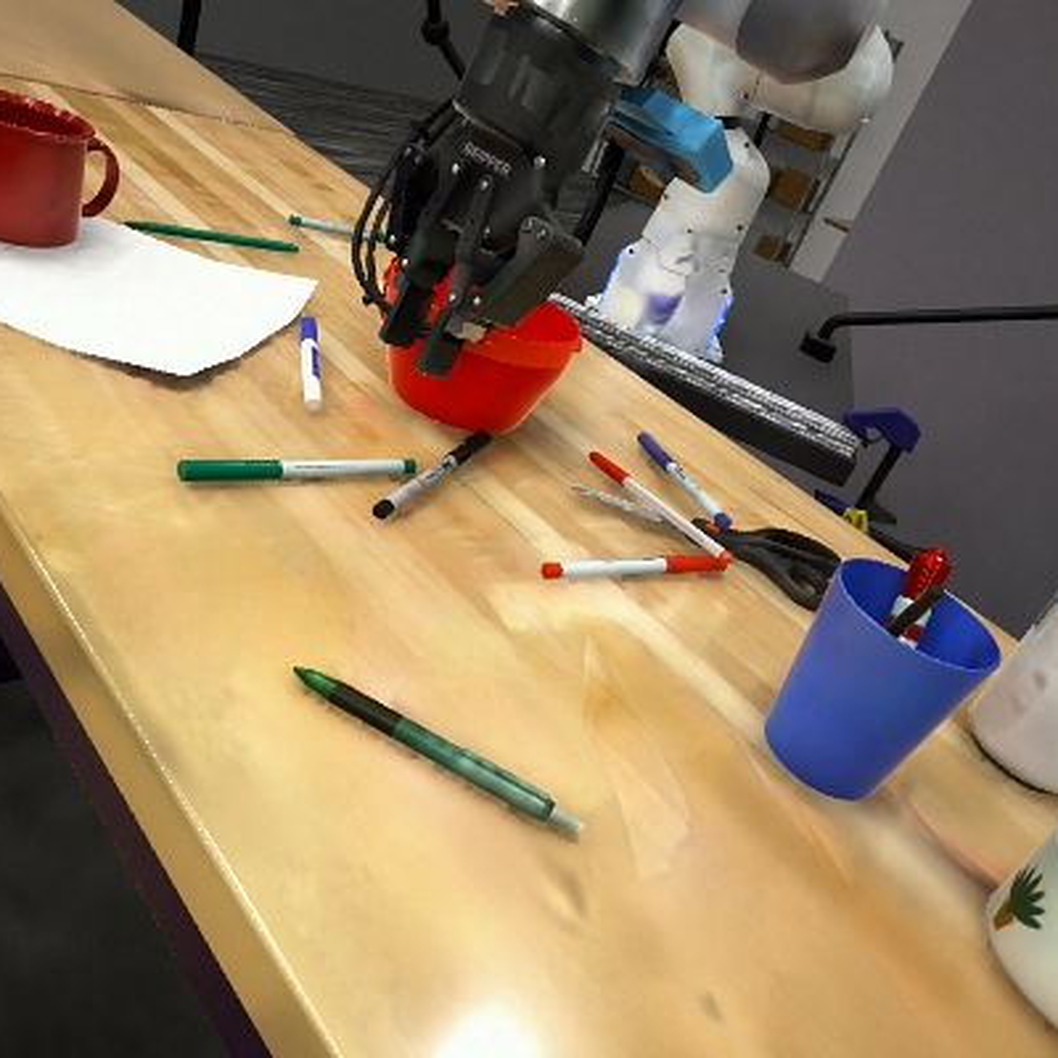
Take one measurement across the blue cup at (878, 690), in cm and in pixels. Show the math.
Actual size ~ 7.0 cm
Endpoints: (812, 624), (925, 737)
Size in the image = sqrt((925 - 812)**2 + (737 - 624)**2) = 160 px
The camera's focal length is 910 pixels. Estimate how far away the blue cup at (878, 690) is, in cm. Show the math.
Distance from the camera = focal length * actual size / size in the image = 910 * 7.0 / 160 = 39.8 cm
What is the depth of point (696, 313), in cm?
109.0
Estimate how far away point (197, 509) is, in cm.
45.3
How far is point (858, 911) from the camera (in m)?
0.38
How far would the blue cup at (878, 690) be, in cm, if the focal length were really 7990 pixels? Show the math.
Distance from the camera = focal length * actual size / size in the image = 7990 * 7.0 / 160 = 349.6 cm
